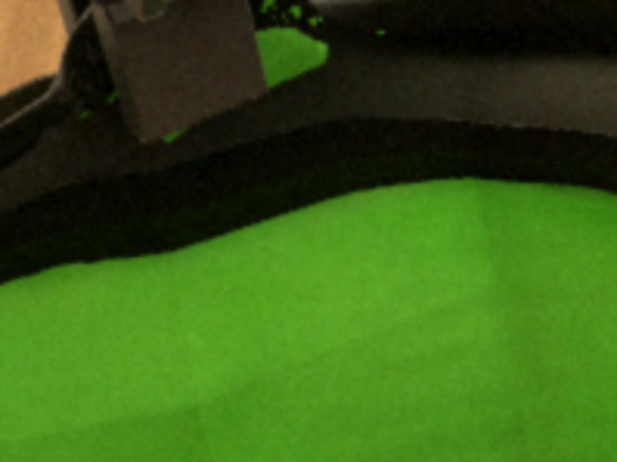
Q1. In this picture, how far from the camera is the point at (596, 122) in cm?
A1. 27.6 centimeters.

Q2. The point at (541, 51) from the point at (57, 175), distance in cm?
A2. 7.7 centimeters.

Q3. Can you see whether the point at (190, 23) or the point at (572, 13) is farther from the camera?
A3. The point at (572, 13).

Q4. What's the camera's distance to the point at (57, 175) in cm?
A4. 24.3 centimeters.

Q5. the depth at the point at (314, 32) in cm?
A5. 24.4 centimeters.

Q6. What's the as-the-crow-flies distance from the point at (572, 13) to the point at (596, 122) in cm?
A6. 1.8 centimeters.

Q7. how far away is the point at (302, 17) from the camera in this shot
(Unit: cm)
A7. 24.1 centimeters.

